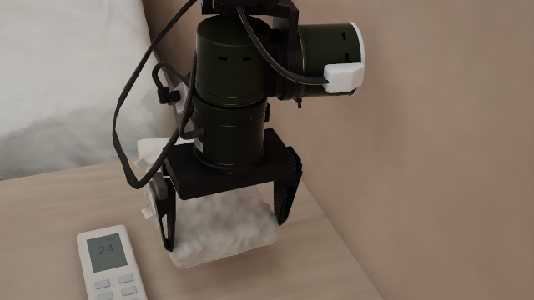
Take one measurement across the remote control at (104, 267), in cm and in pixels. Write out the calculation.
Physical size: about 5.0 cm
Edge pixels: (83, 272), (135, 261)
Size in pixels = sqrt((135 - 83)^2 + (272 - 261)^2) = 53 px
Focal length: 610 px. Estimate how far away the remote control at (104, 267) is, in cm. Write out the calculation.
Depth = focal length * physical size / size in pixels = 610 * 5.0 / 53 = 57.5 cm
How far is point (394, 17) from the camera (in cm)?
50.1
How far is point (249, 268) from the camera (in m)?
0.628
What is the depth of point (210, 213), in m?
0.565
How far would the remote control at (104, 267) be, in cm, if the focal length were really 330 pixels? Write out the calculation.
Depth = focal length * physical size / size in pixels = 330 * 5.0 / 53 = 31.1 cm
